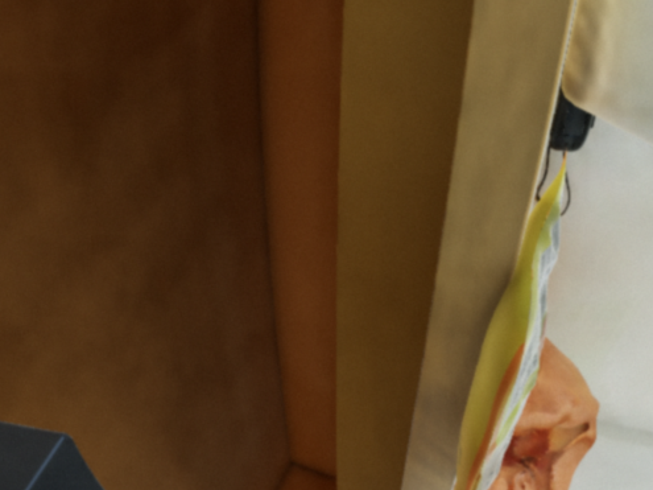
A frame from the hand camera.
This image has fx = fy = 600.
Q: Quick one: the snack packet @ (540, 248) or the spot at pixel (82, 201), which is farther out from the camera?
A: The spot at pixel (82, 201)
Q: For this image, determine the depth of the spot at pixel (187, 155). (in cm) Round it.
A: 38 centimeters
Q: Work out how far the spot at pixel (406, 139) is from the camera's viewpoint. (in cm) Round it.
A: 22 centimeters
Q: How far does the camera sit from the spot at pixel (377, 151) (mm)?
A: 232 millimeters
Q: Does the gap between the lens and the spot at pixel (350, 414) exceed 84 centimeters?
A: No
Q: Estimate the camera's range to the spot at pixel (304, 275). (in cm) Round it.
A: 55 centimeters
